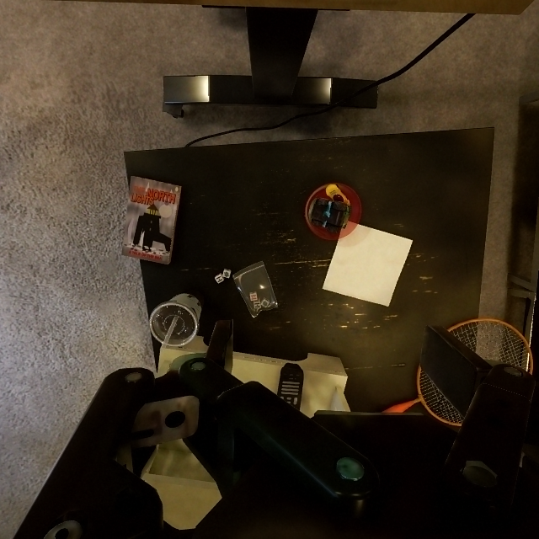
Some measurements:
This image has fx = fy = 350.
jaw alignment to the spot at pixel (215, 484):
9.5 cm to the left, then 32.4 cm down
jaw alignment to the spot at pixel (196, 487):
11.8 cm to the left, then 31.9 cm down
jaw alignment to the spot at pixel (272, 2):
1.6 cm to the left, then 28.3 cm up
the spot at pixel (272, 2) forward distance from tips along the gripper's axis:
34.1 cm
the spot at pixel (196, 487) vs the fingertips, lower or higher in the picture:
lower
